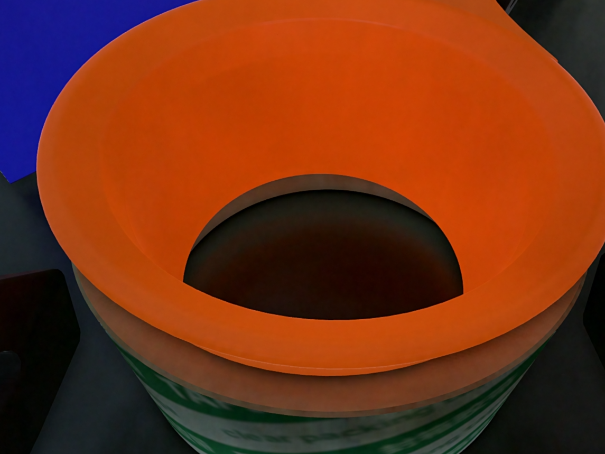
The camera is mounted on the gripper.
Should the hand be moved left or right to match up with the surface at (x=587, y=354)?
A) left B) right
B)
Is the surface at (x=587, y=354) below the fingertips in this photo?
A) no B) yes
B)
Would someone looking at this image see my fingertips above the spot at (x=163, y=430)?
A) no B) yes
B)
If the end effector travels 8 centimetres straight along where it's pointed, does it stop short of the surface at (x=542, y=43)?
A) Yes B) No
A)
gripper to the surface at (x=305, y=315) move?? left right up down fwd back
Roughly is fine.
1 centimetre left; 2 centimetres down; 2 centimetres forward.
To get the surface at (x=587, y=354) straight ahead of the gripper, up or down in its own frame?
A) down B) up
A)
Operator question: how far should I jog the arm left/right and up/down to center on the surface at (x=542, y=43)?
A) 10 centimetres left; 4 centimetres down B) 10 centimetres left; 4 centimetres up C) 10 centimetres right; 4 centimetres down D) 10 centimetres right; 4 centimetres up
D)
